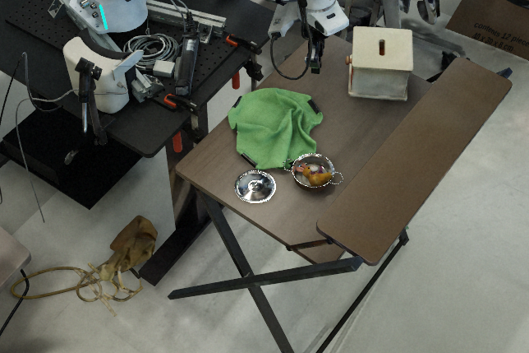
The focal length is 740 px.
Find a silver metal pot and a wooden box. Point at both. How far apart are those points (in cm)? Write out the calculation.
Silver metal pot: at (299, 176), depth ≈ 177.0 cm
Wooden box: at (394, 73), depth ≈ 184.9 cm
Offset in the image plane ≈ 35.1 cm
Depth offset = 184.9 - 177.0 = 7.9 cm
Total distance = √(offset in the image plane² + depth offset²) = √(35.1² + 7.9²) = 36.0 cm
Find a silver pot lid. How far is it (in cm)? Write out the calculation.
Location: (255, 186)
Opposite edges: (234, 186), (275, 186)
Size in pixels = 275 - 234 = 41 px
Physical size ≈ 9.7 cm
Distance from the camera = focal length · physical size / size in pixels = 740 · 9.7 / 41 = 175.1 cm
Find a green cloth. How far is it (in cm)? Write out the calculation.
Location: (259, 120)
Opposite edges: (237, 130), (313, 127)
Size in pixels = √((313 - 237)² + (130 - 127)²) = 76 px
Physical size ≈ 19.0 cm
Distance from the camera = focal length · physical size / size in pixels = 740 · 19.0 / 76 = 185.0 cm
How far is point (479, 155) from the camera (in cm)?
269.6
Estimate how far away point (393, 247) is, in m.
2.46
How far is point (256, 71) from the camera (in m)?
2.00
